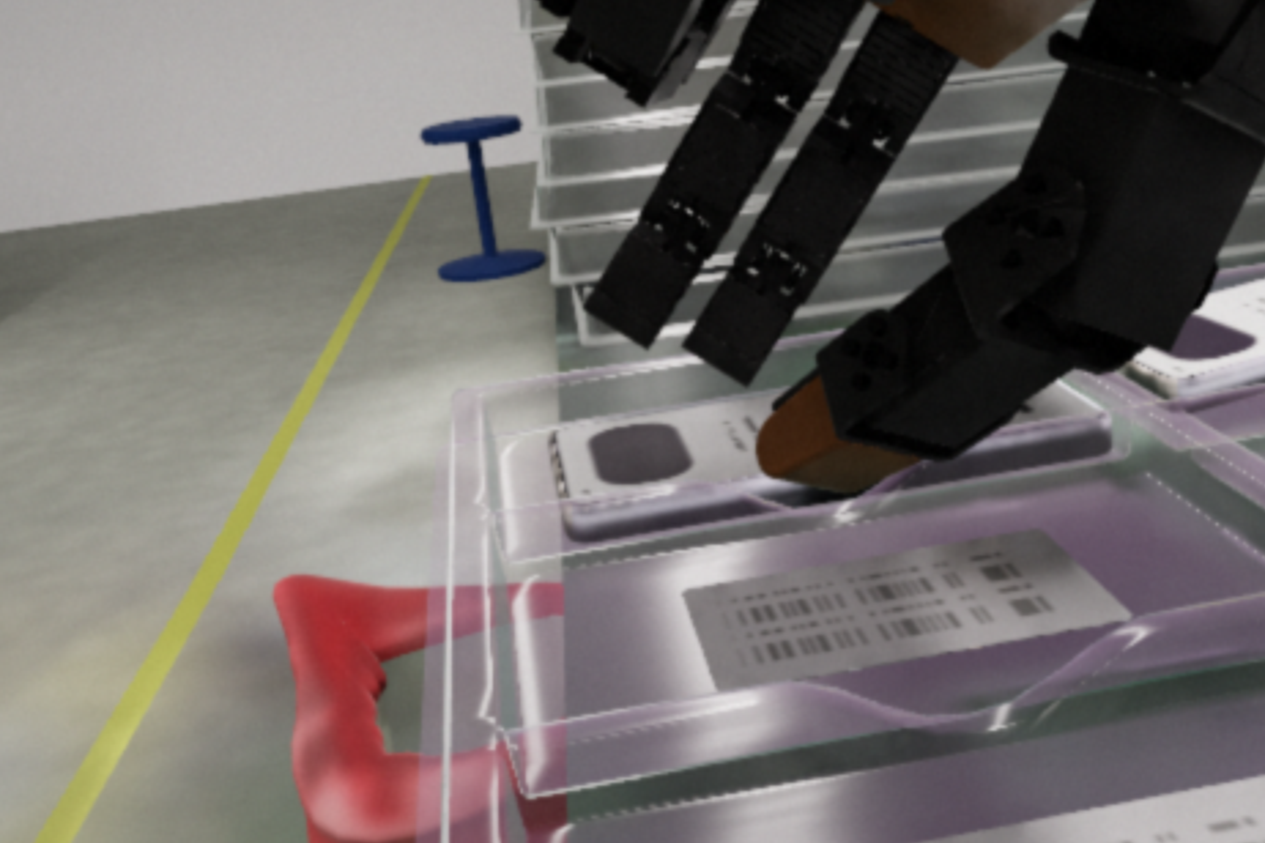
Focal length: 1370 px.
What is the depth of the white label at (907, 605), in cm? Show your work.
Physical size ≈ 8.1 cm
Edges: (698, 642), (1089, 574)
Apparent size = √((1089 − 698)² + (642 − 574)²) = 397 px
Depth = focal length × physical size / apparent size = 1370 × 8.1 / 397 = 28.0 cm
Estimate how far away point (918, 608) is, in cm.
27.4
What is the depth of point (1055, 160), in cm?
25.2
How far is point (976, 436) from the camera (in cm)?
29.7
